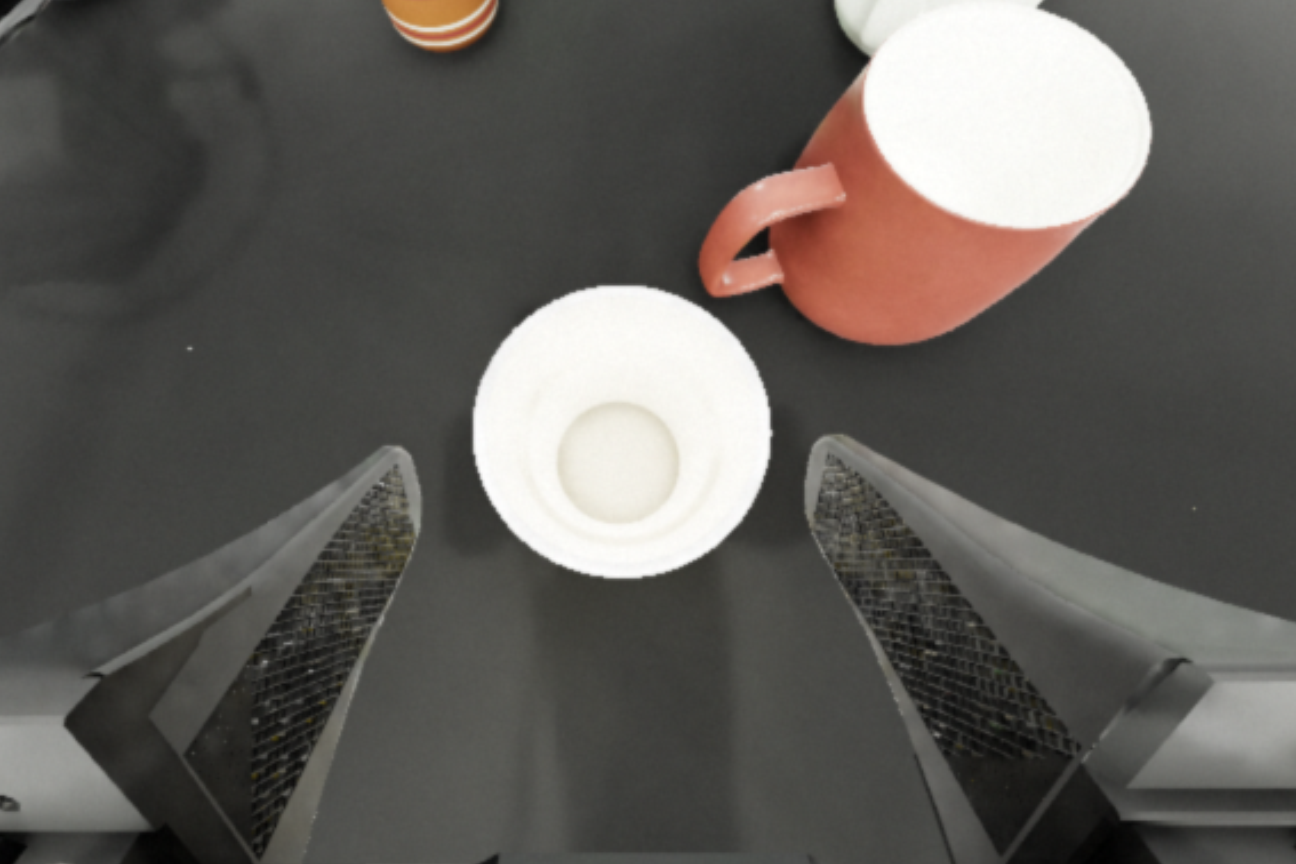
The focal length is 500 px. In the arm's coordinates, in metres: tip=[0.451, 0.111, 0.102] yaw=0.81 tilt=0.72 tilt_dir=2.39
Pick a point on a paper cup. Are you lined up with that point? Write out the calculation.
Paper cup: at (613, 412)
Where the gripper would land if it went straight down: (615, 494)
Offset right in the image ≈ 0.000 m
Offset up in the image ≈ 0.033 m
Image right, in the arm's axes = (cos(yaw), sin(yaw)) = (cos(0.81), sin(0.81)) = (0.689, 0.724)
Image up, in the arm's axes = (-sin(yaw), cos(yaw)) = (-0.724, 0.689)
Move = offset right × image right + offset up × image up = 0.000 × (0.689, 0.724) + 0.033 × (-0.724, 0.689) = (-0.024, 0.023) m
New position = tip + move = (0.451, 0.111) + (-0.024, 0.023) = (0.427, 0.134) m
Length of the move = √((-0.024)² + 0.023²) = 0.033 m
Lined up (within 0.02 m)? 0.033 ≥ 0.02, so no
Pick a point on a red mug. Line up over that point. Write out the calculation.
Red mug: at (1032, 117)
Where the gripper would land if it went straight down: (615, 494)
Offset right in the image ≈ 0.149 m
Offset up in the image ≈ 0.124 m
Image right, in the arm's axes = (cos(yaw), sin(yaw)) = (cos(0.81), sin(0.81)) = (0.689, 0.724)
Image up, in the arm's axes = (-sin(yaw), cos(yaw)) = (-0.724, 0.689)
Move = offset right × image right + offset up × image up = 0.149 × (0.689, 0.724) + 0.124 × (-0.724, 0.689) = (0.013, 0.193) m
New position = tip + move = (0.451, 0.111) + (0.013, 0.193) = (0.464, 0.304) m
Length of the move = √(0.013² + 0.193²) = 0.193 m
Lined up before the move (within 0.02 m)? 0.193 ≥ 0.02, so no
